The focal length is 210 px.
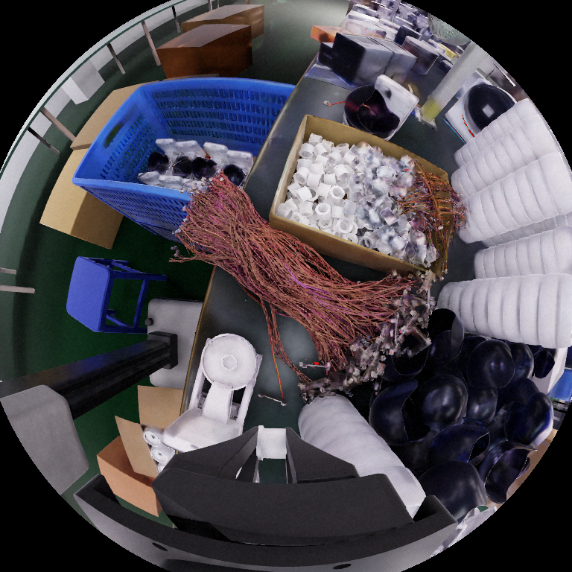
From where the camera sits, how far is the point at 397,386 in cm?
26.7

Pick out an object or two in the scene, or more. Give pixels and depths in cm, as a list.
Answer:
- blue stool (96, 276): 64.4 cm
- white flanged connector (272, 439): 10.0 cm
- box (366, 66): 32.9 cm

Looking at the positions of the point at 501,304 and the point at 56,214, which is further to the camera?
the point at 56,214

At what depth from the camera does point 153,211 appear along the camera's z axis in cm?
57.5

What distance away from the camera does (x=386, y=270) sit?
34.8 cm

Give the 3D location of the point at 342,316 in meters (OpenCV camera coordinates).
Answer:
(0.087, 0.048, 0.317)

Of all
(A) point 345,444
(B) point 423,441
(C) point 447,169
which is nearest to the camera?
(A) point 345,444

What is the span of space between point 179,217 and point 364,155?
0.533 metres

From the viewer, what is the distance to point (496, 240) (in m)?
0.350

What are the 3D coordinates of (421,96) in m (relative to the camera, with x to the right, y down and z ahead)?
(0.500, -0.698, 0.439)

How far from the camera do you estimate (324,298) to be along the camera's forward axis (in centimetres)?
31.9

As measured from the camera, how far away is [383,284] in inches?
11.98

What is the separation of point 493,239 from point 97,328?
1390 millimetres

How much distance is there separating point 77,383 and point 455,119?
1326 mm

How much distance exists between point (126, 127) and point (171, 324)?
2.927ft

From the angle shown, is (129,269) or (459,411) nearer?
(459,411)

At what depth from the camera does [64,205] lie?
69.6cm

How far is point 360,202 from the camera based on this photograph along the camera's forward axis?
11.81 inches
